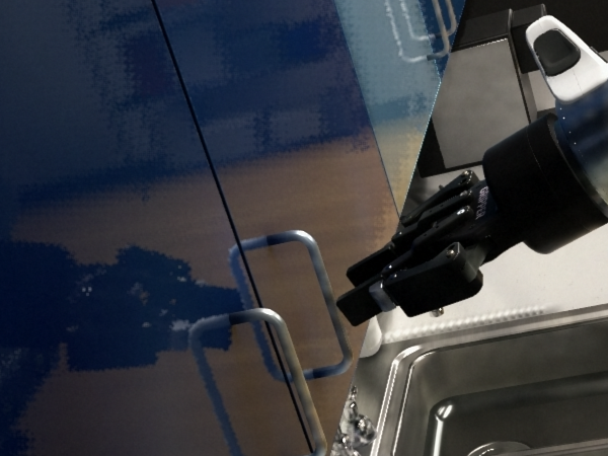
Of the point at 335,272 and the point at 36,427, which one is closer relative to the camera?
the point at 36,427

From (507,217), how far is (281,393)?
178 millimetres

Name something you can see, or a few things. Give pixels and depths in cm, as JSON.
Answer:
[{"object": "cupboard door", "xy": [407, 72], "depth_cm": 140.9}]

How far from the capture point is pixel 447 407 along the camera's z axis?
222.6 centimetres

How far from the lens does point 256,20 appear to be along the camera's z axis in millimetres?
891

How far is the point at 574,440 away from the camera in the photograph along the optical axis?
2.043 m

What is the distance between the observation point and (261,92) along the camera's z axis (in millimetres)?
868

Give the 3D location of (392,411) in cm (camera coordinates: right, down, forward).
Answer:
(14.5, 30.2, 204.7)

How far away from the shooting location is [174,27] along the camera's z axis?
73.0 cm

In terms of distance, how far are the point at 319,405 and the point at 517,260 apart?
1.638 meters

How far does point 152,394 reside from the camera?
1.968ft

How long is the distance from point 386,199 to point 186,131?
48.0 centimetres

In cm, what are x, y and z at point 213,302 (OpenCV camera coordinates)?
(-5.1, 4.2, 70.0)

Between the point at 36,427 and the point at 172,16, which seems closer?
the point at 36,427

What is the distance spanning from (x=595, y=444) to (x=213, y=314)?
1.218m

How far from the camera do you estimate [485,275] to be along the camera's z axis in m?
2.416

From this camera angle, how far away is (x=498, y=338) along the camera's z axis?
7.126 feet
